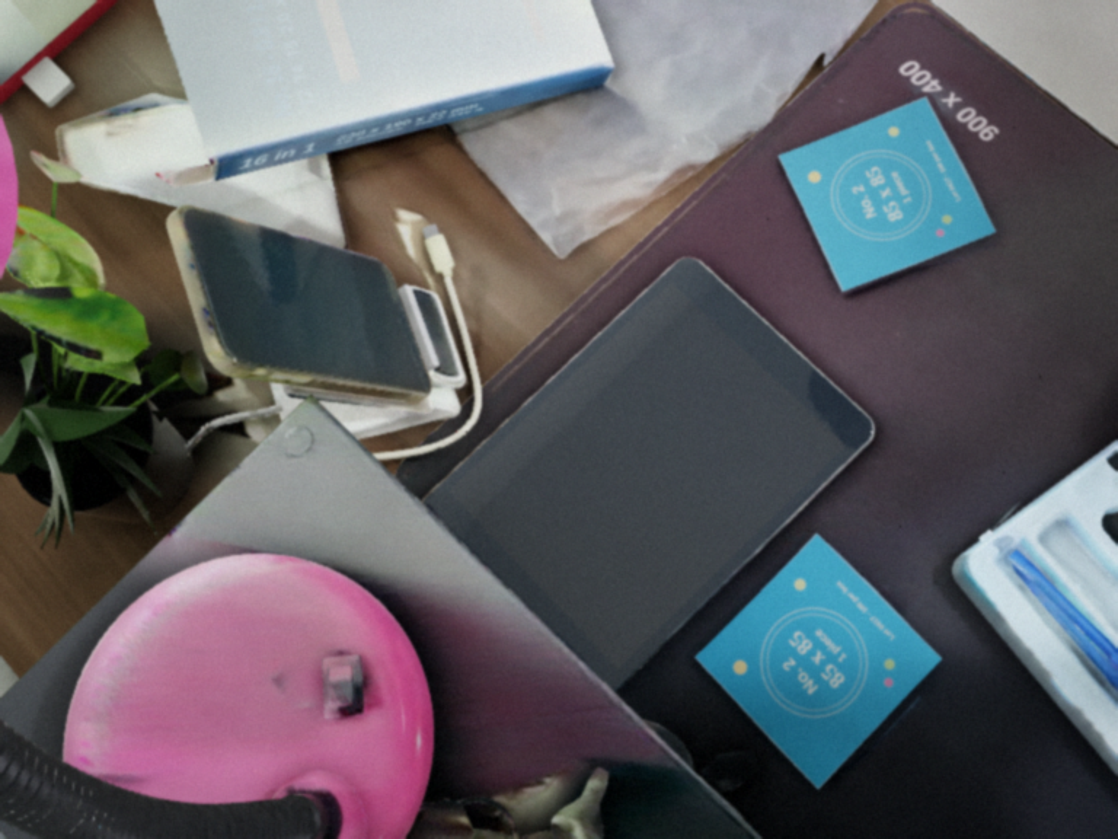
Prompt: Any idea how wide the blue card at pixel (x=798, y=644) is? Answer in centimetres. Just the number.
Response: 8.4

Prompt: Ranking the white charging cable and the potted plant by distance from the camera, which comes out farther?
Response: white charging cable

